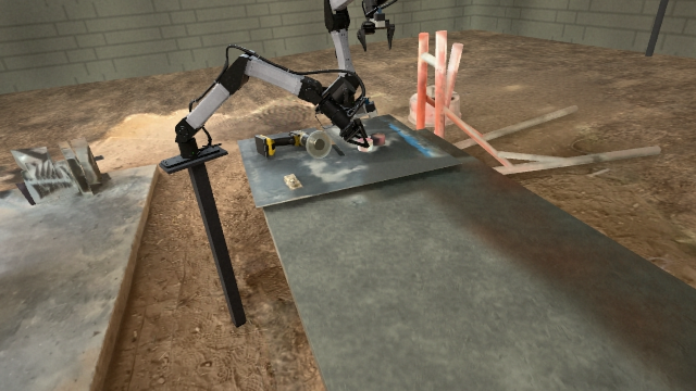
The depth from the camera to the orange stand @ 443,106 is 2.5 meters.
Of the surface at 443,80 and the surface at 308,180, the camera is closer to the surface at 308,180.
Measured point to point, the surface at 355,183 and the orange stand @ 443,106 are 1.4 meters apart.
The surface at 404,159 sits 1.4 meters from the camera.
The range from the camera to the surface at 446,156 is 1.3 meters.
